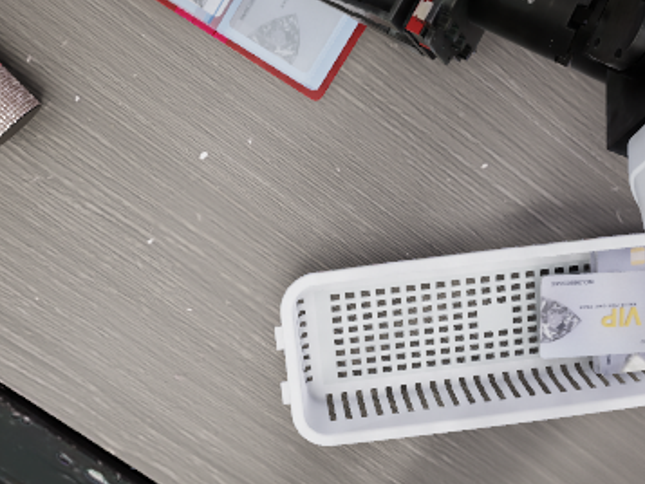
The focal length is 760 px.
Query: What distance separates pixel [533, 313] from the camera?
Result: 49.6 centimeters.
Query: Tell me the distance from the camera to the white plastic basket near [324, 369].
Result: 49.2 centimeters.
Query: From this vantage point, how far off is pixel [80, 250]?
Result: 46.5 centimeters.
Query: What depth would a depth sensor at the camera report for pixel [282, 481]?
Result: 51.0 centimeters.
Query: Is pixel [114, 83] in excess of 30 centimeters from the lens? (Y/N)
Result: Y.
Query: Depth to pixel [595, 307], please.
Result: 48.3 centimeters.
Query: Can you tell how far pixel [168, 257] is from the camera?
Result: 47.1 centimeters.
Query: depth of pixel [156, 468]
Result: 50.1 centimeters.
